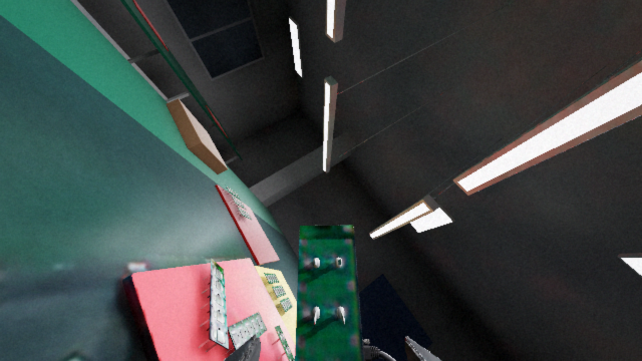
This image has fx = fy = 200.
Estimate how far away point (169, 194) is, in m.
0.459
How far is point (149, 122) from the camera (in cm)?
60.4
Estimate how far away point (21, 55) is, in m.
0.294
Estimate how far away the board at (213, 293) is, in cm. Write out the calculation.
Physical span ≈ 14.4 cm
Opposite edges: (213, 259), (213, 347)
Apparent span = 347 − 259 = 88 px
Depth = focal length × physical span / apparent span = 200 × 14.4 / 88 = 32.7 cm
